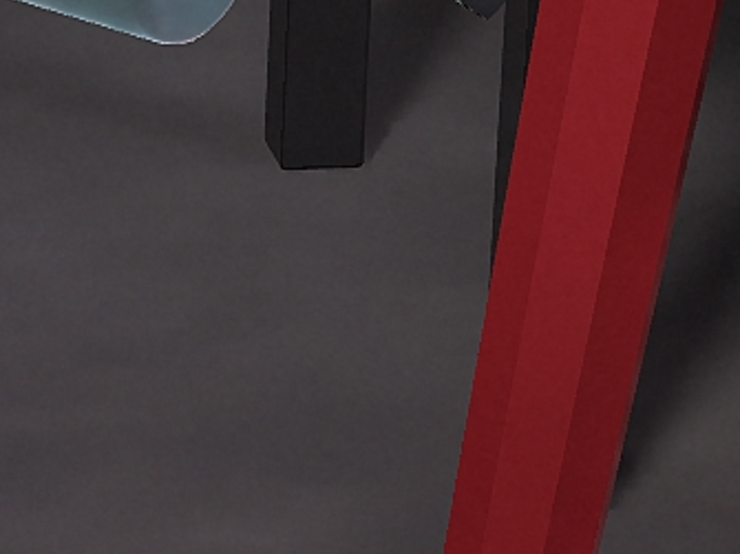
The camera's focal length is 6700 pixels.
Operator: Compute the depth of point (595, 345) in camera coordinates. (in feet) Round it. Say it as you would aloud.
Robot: Six feet.
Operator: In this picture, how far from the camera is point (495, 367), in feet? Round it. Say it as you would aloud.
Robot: Six feet.
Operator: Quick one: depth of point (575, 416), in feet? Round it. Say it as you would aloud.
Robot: Six feet.
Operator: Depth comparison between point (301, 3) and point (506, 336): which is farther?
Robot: Point (301, 3).
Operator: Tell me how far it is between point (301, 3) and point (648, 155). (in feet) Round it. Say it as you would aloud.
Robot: Two feet.
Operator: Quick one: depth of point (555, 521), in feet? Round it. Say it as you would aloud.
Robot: Six feet.
